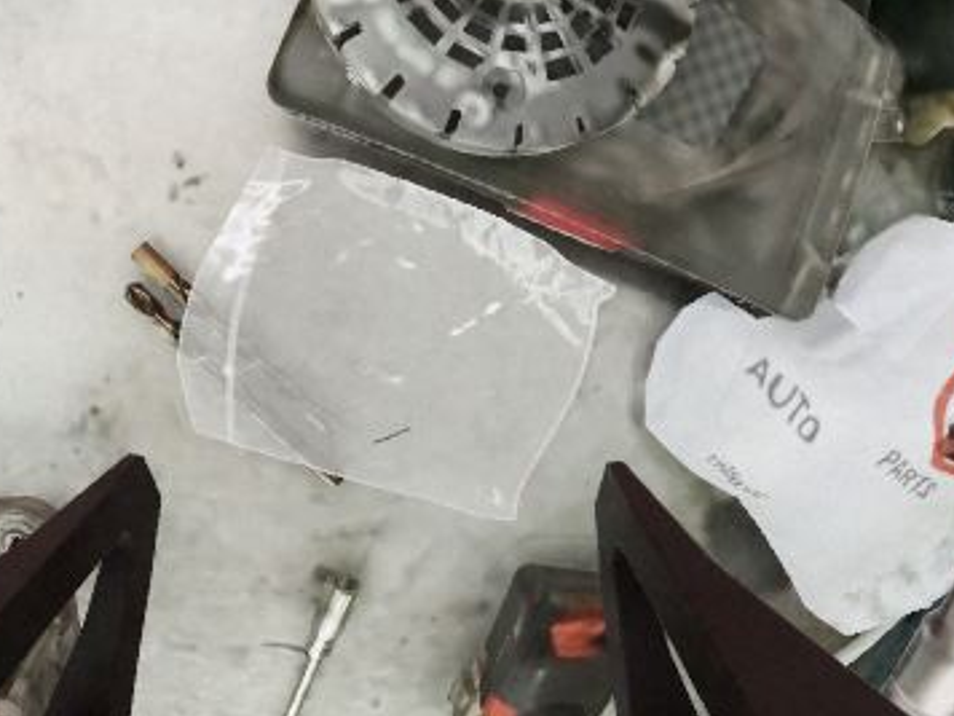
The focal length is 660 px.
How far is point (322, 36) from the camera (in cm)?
17.4
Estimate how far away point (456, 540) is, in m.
0.269
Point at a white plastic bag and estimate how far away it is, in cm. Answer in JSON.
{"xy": [880, 457], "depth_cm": 20.8}
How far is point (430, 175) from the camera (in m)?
0.239
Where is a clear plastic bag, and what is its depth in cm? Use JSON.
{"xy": [368, 290], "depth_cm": 23.9}
